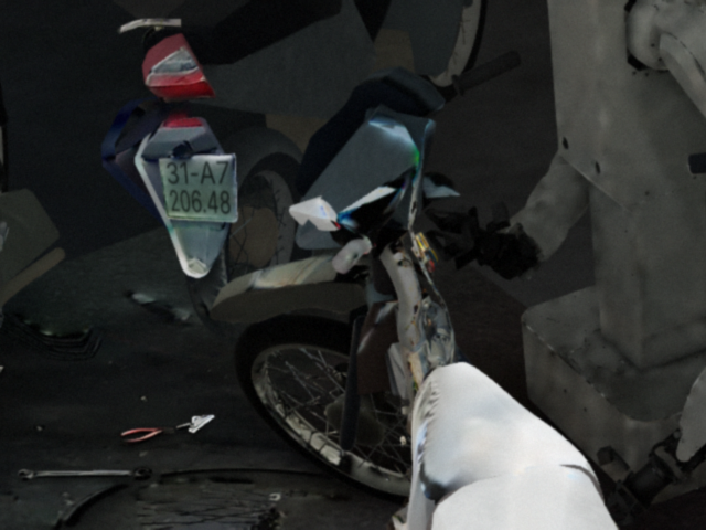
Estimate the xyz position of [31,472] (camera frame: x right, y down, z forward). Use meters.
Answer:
(-0.672, 0.432, 5.058)

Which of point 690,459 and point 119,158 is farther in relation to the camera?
point 119,158

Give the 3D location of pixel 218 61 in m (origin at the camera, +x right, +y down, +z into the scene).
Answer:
(-0.273, -0.414, 4.925)

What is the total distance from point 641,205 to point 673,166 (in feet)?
0.311

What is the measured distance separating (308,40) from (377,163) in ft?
4.428

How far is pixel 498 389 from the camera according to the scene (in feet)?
12.415

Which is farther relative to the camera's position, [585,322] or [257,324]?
[585,322]

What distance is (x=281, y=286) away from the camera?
4.420m

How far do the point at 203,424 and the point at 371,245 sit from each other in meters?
1.349

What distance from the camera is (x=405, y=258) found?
4.172 m

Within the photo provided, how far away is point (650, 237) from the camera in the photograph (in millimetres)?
4572

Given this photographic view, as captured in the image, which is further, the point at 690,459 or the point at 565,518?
the point at 690,459

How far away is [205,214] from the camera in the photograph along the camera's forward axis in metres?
5.002

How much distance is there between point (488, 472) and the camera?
11.620 feet

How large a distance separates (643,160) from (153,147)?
1.105 meters

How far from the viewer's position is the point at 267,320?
4571 millimetres

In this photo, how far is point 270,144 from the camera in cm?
528.0

